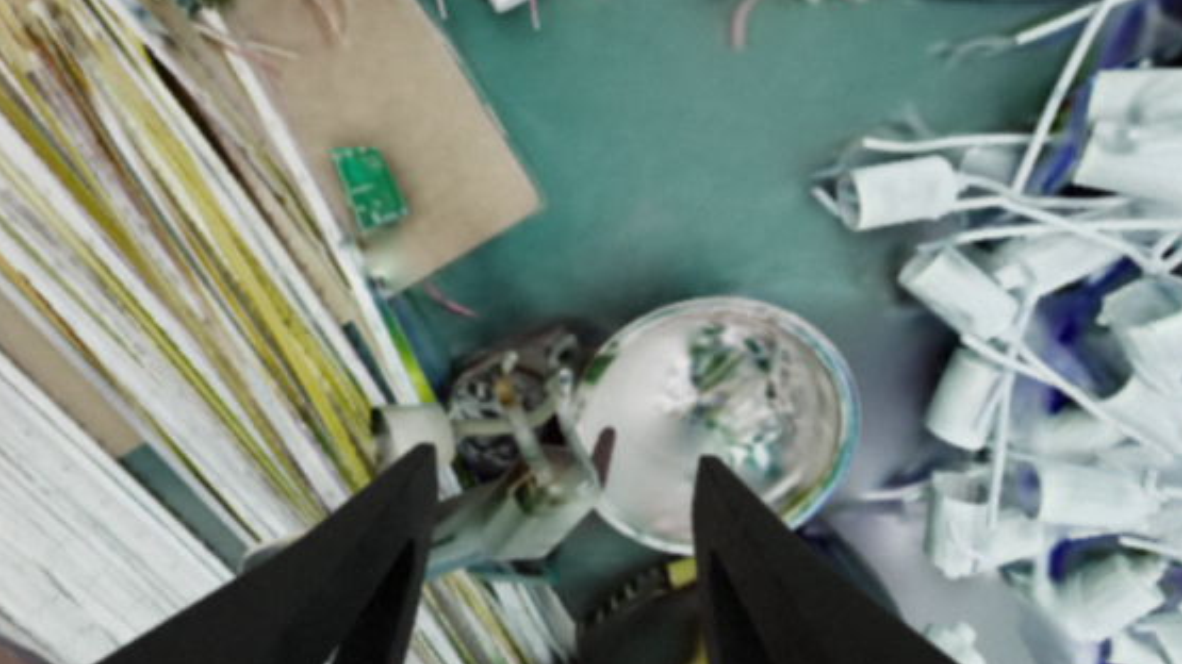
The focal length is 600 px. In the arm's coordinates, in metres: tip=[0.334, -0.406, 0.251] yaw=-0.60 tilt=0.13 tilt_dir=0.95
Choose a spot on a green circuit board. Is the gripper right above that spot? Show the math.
Green circuit board: at (367, 188)
Going straight down, the gripper lands at: (580, 228)
Error right in the picture ≈ -0.093 m
Error up in the picture ≈ 0.017 m
Picture right, in the arm's axes = (cos(yaw), sin(yaw)) = (cos(-0.60), sin(-0.60)) = (0.825, -0.565)
Picture up, in the arm's axes = (-sin(yaw), cos(yaw)) = (0.565, 0.825)
Move = error right × picture right + error up × picture up = -0.093 × (0.825, -0.565) + 0.017 × (0.565, 0.825) = (-0.067, 0.067) m
New position = tip + move = (0.334, -0.406) + (-0.067, 0.067) = (0.267, -0.339) m
Distance to move = √((-0.067)² + 0.067²) = 0.095 m
Lined up (within 0.02 m)? 0.095 ≥ 0.02, so no
